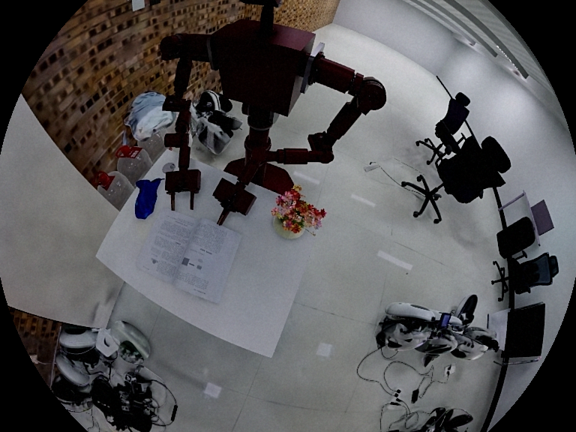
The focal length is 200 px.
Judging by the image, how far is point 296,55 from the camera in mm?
445

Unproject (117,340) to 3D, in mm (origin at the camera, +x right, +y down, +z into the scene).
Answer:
(-1175, 860, 850)

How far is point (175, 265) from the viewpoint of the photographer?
0.635 meters

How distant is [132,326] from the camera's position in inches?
39.82

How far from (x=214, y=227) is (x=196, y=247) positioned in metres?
0.098

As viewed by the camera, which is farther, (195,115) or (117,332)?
(195,115)

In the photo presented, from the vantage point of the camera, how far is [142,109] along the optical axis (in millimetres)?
1090

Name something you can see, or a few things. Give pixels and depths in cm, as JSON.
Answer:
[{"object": "blue cloth", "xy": [148, 206], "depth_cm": 68.2}, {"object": "cream flower pot", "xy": [292, 218], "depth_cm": 63.9}]

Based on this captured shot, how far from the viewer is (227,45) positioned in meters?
0.456

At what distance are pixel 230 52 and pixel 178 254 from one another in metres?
0.717

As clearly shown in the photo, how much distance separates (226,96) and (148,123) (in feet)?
2.853

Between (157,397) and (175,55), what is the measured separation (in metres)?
2.051

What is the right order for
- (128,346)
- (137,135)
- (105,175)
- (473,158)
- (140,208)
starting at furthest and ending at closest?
(473,158) → (137,135) → (105,175) → (128,346) → (140,208)

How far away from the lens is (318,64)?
0.497 m

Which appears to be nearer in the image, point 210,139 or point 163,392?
point 163,392

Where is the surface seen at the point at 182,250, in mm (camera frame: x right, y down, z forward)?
(-383, 127, 662)

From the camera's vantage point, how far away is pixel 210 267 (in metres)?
0.645

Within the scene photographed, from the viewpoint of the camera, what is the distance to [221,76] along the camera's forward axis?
0.594 meters
